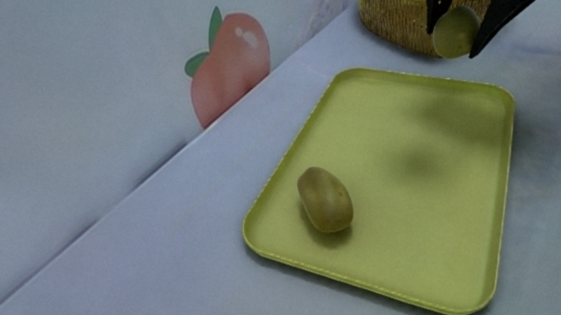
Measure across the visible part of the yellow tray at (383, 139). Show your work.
Real span ≈ 22.6 cm
Edge pixels: (272, 174), (505, 203)
Span in pixels = √((505 - 272)² + (203 - 174)²) = 235 px
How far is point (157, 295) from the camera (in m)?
0.340
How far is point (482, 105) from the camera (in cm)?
46.9
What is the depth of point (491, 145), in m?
0.422
